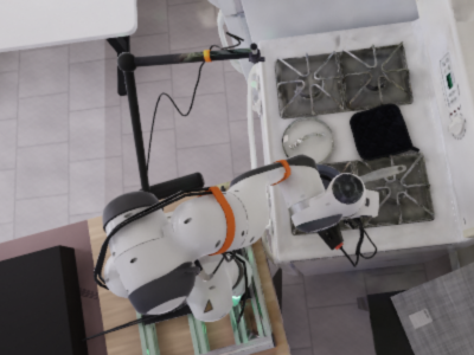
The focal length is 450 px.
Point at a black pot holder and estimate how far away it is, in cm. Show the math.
Position in the image: (385, 124)
Opposite edges: (354, 140), (406, 126)
Apparent size = √((406 - 354)² + (140 - 126)²) = 54 px
Actual size ≈ 17.3 cm
Distance from the camera = focal length · actual size / apparent size = 450 · 17.3 / 54 = 144.2 cm
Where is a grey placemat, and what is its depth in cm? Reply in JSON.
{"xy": [454, 329], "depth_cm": 143.6}
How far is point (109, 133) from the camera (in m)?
2.494
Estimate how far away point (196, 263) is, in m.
0.822
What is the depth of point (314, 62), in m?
1.538
